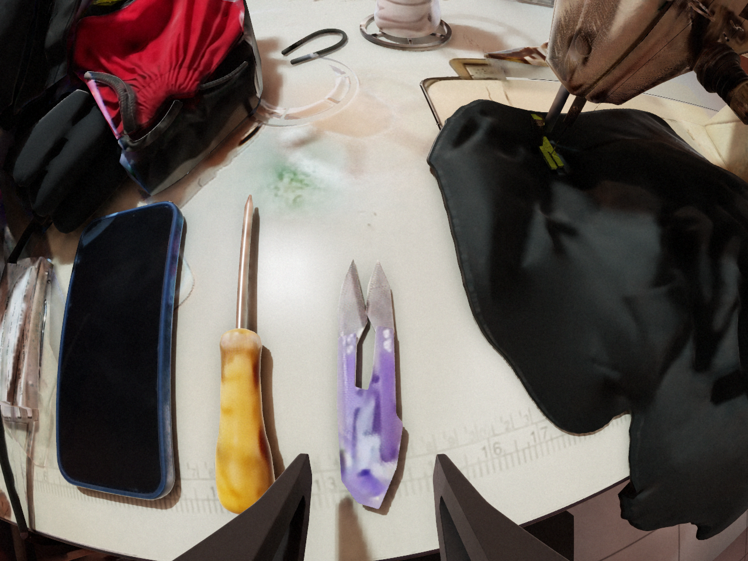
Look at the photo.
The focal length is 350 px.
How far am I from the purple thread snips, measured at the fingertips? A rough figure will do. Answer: Estimated at 3 centimetres.
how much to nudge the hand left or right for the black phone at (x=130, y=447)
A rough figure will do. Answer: That's 12 centimetres to the left.
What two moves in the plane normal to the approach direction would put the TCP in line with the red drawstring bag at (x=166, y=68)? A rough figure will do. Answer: 13 centimetres to the left and 17 centimetres up to line up with the red drawstring bag at (x=166, y=68).
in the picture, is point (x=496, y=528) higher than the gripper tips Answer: No.
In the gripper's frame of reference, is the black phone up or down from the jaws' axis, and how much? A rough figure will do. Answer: About 2 centimetres down.
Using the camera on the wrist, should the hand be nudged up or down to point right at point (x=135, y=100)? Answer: Up in the wrist-cam view.
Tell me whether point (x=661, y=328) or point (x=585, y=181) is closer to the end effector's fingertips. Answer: Point (x=661, y=328) — that one's closer.
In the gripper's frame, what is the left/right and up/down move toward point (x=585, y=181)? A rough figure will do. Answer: Aligning the claw with point (x=585, y=181) in the end effector's frame takes 13 centimetres to the right and 9 centimetres up.
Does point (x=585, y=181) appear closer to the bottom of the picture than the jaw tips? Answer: No.
